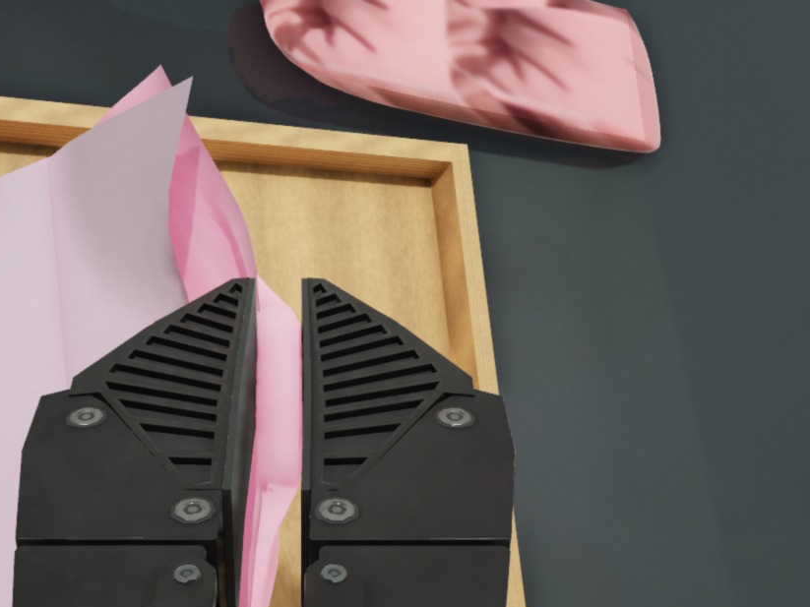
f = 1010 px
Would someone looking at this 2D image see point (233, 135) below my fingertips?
no
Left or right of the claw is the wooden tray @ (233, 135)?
left
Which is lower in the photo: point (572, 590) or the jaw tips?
point (572, 590)
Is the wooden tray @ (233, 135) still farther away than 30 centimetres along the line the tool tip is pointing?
no
